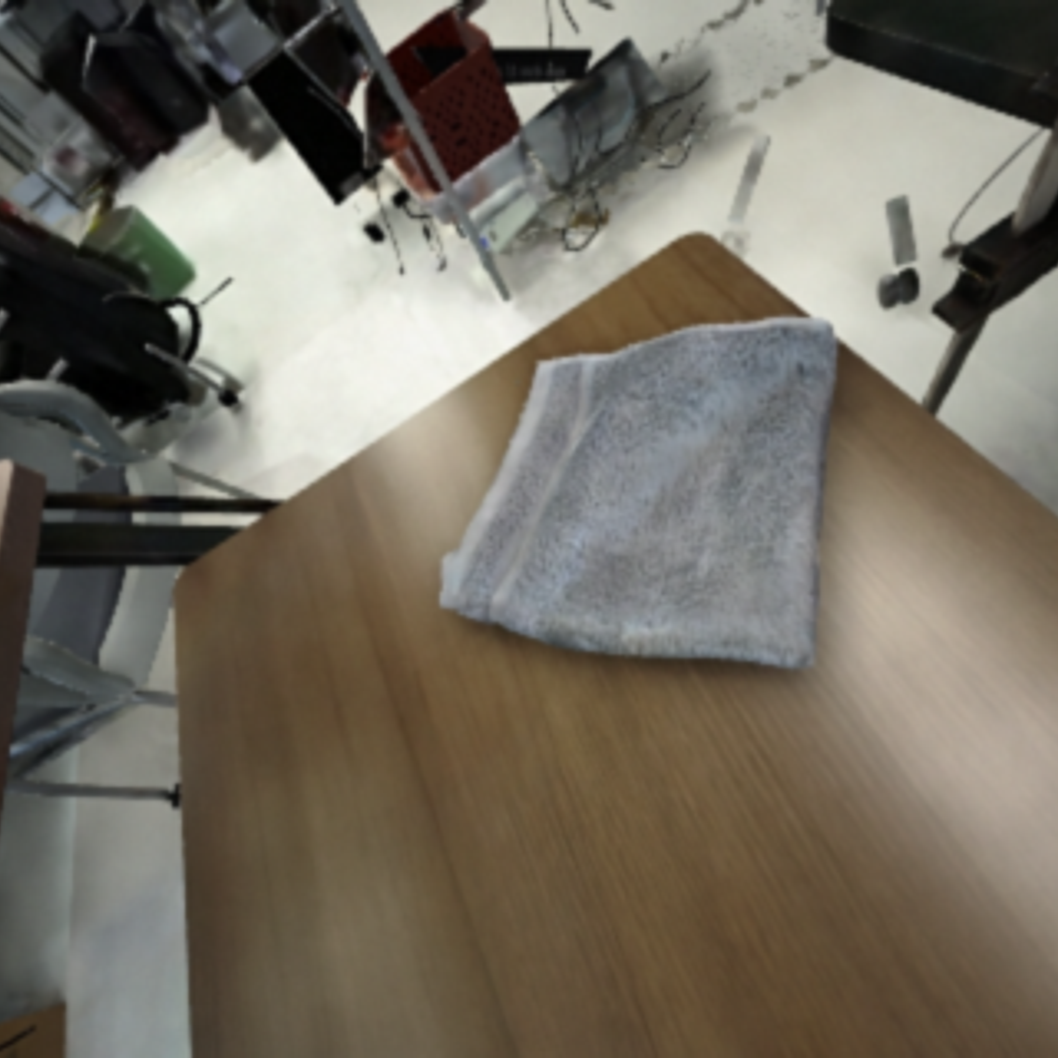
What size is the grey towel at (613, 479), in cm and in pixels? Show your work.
Physical span: about 16.2 cm
Edge pixels: (499, 471), (823, 494)
Span in the image = sqrt((823 - 499)^2 + (494 - 471)^2) = 325 px
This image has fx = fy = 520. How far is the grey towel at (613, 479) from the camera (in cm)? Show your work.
Distance = focal length * physical span / span in the image = 520 * 16.2 / 325 = 25.9 cm
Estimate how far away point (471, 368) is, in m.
1.42
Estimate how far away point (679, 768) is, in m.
0.22
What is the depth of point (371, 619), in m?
0.31
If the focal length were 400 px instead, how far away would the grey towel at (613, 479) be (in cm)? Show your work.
Distance = focal length * physical span / span in the image = 400 * 16.2 / 325 = 19.9 cm
